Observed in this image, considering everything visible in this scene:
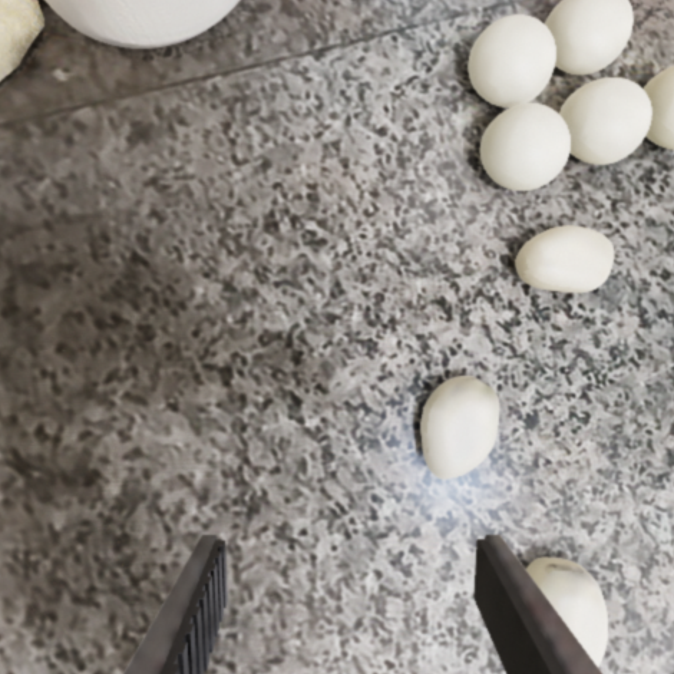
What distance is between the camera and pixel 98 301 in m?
0.224

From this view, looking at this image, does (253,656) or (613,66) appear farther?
(613,66)

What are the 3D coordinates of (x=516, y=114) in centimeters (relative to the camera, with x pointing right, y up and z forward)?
(10.6, 13.4, 20.9)

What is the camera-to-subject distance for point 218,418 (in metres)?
0.227

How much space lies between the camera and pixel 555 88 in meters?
0.245

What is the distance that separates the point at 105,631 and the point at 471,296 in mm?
297

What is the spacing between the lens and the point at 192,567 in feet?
0.332

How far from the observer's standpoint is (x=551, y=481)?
239 millimetres

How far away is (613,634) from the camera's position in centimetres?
23.9

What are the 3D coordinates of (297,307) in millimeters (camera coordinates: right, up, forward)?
(-27, 21, 231)

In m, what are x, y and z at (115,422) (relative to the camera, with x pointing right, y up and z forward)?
(-0.137, -0.050, 0.223)

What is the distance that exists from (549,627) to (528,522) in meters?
0.172

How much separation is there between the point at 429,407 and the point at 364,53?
241 millimetres

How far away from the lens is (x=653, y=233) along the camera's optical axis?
0.809 ft

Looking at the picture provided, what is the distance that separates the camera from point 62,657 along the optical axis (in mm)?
220

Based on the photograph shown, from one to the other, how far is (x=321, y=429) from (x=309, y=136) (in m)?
0.192

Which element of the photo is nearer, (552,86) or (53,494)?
(53,494)

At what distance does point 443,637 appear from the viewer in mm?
233

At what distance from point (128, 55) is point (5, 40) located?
6.7 centimetres

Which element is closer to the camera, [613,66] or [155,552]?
[155,552]

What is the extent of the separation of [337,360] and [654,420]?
8.12 inches
